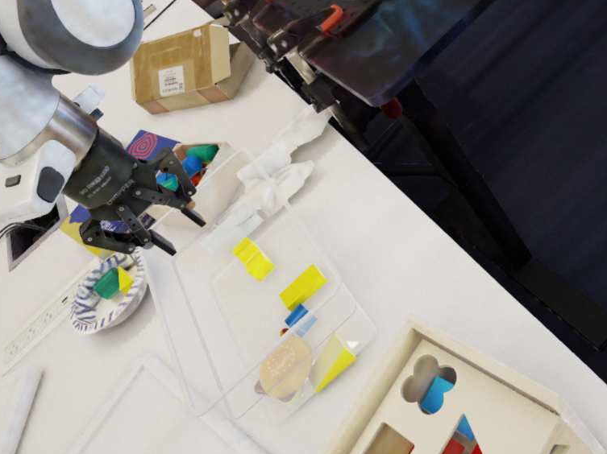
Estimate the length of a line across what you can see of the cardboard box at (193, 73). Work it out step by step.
Real size ≈ 15.1 cm
Endpoints: (180, 31), (203, 105)
Size in the image = √((203 − 180)² + (105 − 31)²) = 77 px
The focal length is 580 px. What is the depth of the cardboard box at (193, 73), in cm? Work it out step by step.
Distance from the camera = focal length × real size / size in the image = 580 × 15.1 / 77 = 113.7 cm
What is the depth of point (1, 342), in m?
1.04
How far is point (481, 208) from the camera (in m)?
1.22
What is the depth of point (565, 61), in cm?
185.5
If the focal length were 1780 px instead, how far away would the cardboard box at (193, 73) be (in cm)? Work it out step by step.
Distance from the camera = focal length × real size / size in the image = 1780 × 15.1 / 77 = 349.1 cm
